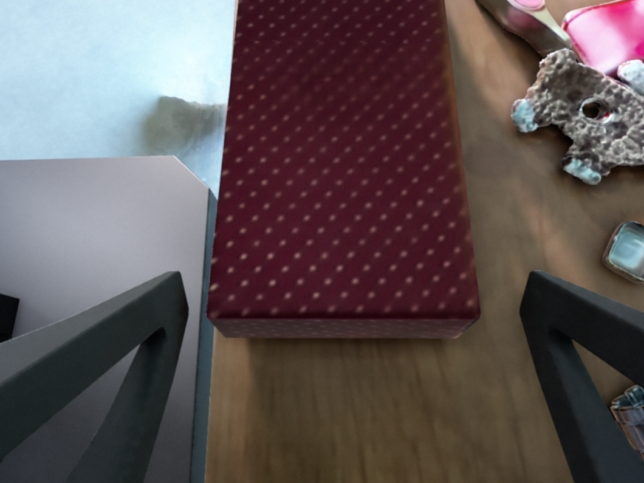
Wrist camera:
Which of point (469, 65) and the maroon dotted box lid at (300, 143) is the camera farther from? Point (469, 65).
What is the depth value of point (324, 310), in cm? I'd estimate 10.3 centimeters.
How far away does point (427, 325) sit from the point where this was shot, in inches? Maybe 4.3 inches.
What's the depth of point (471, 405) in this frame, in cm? Its depth is about 13.1 centimeters.
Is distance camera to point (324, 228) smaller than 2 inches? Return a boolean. false
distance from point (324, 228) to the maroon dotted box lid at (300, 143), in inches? Looks like 1.0 inches.
